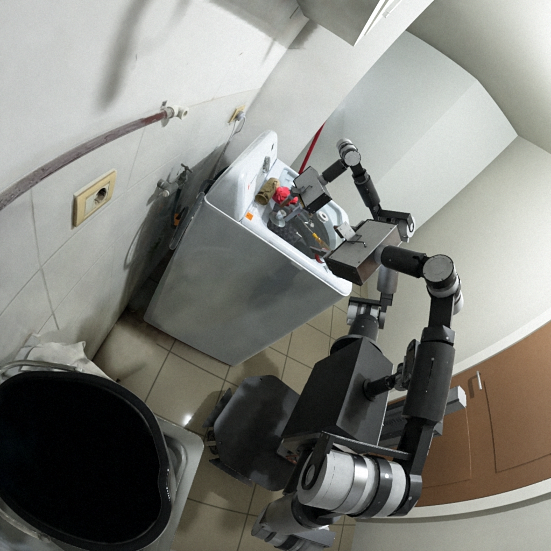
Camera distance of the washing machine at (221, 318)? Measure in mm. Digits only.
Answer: 1214
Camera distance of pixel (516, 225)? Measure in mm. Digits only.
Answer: 1431
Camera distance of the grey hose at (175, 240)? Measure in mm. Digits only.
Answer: 843
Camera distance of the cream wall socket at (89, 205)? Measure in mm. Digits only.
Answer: 439
